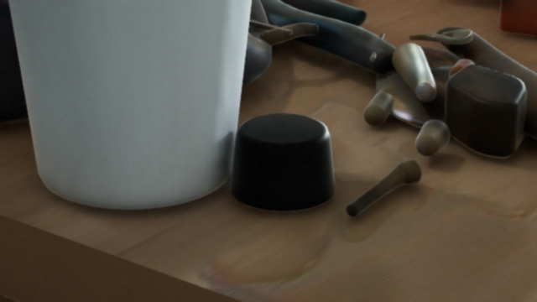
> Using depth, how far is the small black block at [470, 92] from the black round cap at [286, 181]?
about 7.1 cm
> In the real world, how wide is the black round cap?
about 2.8 cm
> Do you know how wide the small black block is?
about 2.5 cm
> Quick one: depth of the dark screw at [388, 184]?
about 48.6 cm
